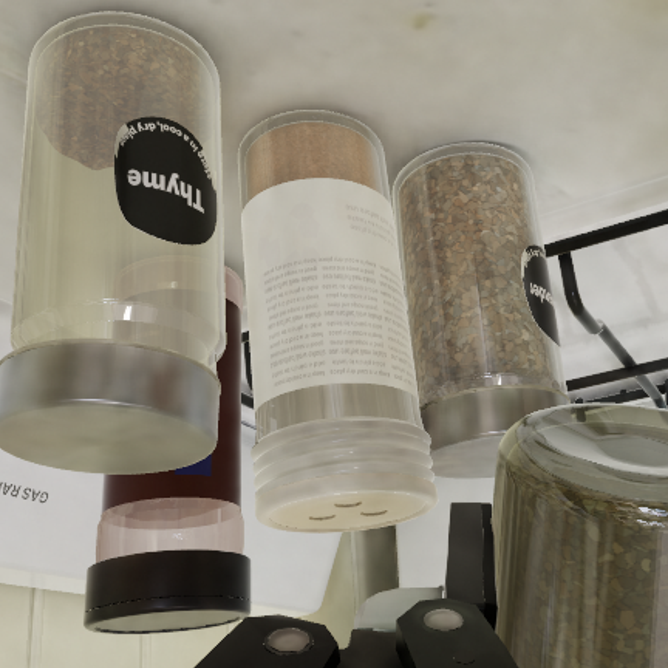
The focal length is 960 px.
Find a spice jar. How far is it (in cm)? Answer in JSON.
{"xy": [149, 214], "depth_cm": 20.0}
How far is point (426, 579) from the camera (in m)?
0.737
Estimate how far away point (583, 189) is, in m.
0.317
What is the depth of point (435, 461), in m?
0.262
